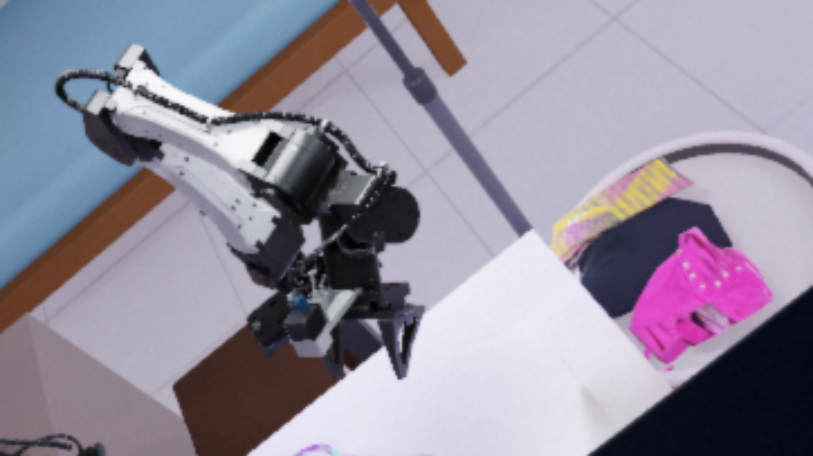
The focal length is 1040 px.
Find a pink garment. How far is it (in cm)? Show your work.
Location: (699, 290)
Opposite edges: (629, 326), (747, 256)
Apparent size = √((747 − 629)² + (326 − 256)²) = 137 px
Actual size ≈ 17.1 cm
Distance from the camera = focal length × actual size ÷ apparent size = 1040 × 17.1 ÷ 137 = 129.8 cm
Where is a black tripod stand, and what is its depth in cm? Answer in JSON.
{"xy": [441, 120], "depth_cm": 145.1}
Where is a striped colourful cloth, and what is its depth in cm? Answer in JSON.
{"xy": [632, 198], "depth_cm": 143.7}
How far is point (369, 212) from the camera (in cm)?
100.7
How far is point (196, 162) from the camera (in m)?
1.235
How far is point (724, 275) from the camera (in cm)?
130.2
